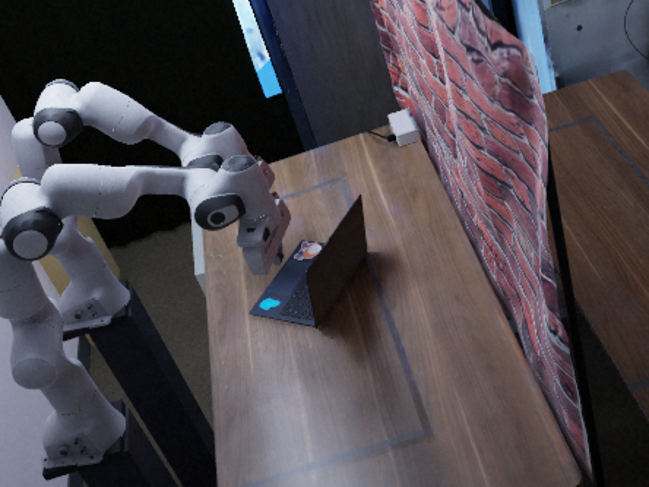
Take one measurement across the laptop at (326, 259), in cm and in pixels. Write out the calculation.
Real size ≈ 35.3 cm
Edges: (283, 320), (362, 211)
Size in pixels = sqrt((362 - 283)^2 + (320 - 211)^2) = 135 px
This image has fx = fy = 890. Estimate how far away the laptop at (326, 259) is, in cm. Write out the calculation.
Depth = focal length * real size / size in pixels = 890 * 35.3 / 135 = 232.7 cm
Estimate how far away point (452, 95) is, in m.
1.794
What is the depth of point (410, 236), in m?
2.441
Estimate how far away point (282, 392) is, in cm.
214.0
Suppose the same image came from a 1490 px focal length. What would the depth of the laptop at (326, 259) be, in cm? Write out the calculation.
Depth = focal length * real size / size in pixels = 1490 * 35.3 / 135 = 389.6 cm
